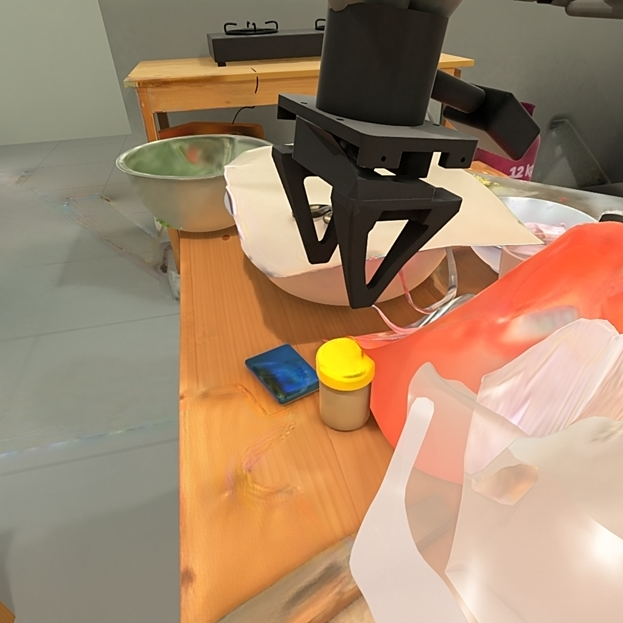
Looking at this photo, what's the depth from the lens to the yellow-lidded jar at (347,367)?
Around 0.318 metres.
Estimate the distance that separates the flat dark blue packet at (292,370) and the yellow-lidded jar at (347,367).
Straight line: 0.084 metres.
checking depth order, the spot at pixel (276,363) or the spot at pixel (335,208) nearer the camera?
The spot at pixel (335,208).
